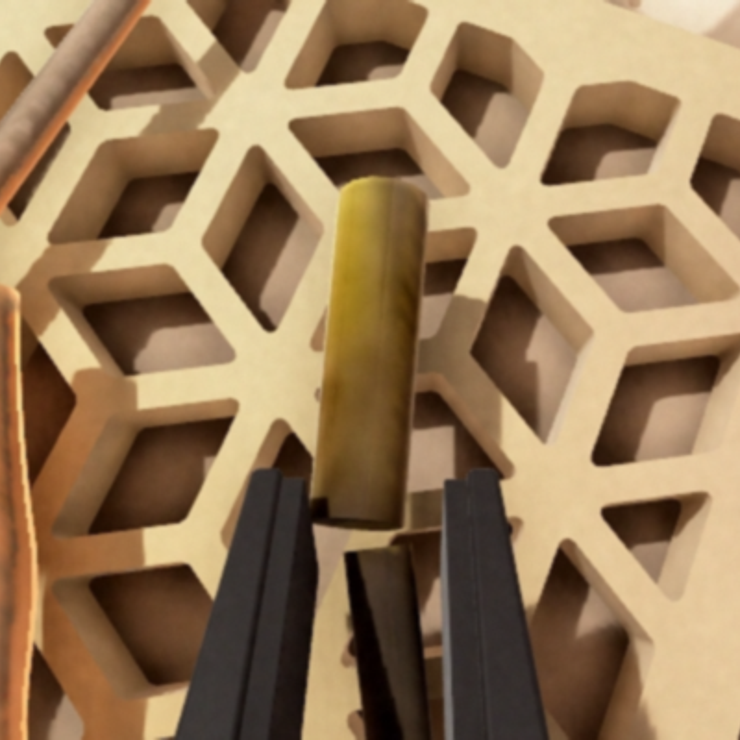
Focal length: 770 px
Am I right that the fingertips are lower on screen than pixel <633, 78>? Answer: yes
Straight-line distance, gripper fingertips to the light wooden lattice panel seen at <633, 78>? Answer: 109 mm
